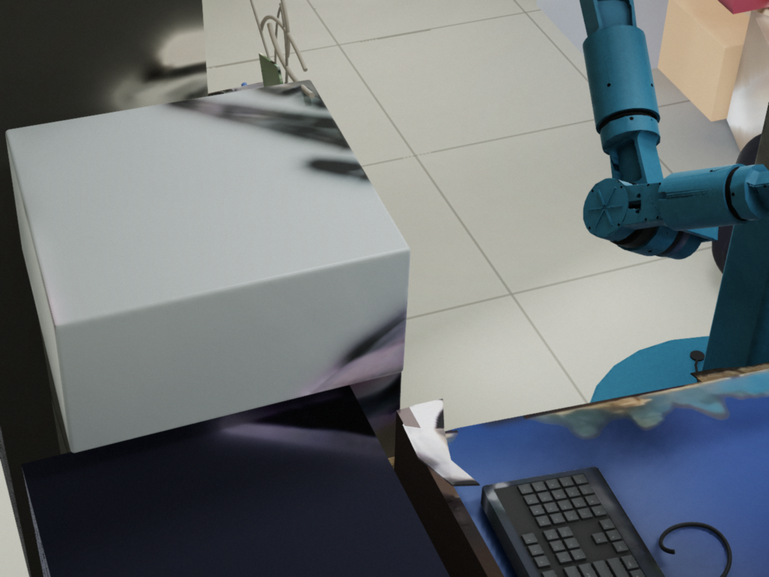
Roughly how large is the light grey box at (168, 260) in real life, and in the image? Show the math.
Actual size ≈ 42.7 cm
Edge pixels: (33, 293), (386, 208)
Apparent size = √((386 − 33)² + (293 − 208)²) = 363 px
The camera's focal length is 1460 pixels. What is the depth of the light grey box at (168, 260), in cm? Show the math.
Depth = focal length × actual size / apparent size = 1460 × 42.7 / 363 = 171.7 cm
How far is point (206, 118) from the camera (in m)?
1.907
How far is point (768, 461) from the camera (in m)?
1.846
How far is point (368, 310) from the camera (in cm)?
172.9
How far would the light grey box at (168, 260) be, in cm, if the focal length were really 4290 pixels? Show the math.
Depth = focal length × actual size / apparent size = 4290 × 42.7 / 363 = 504.6 cm
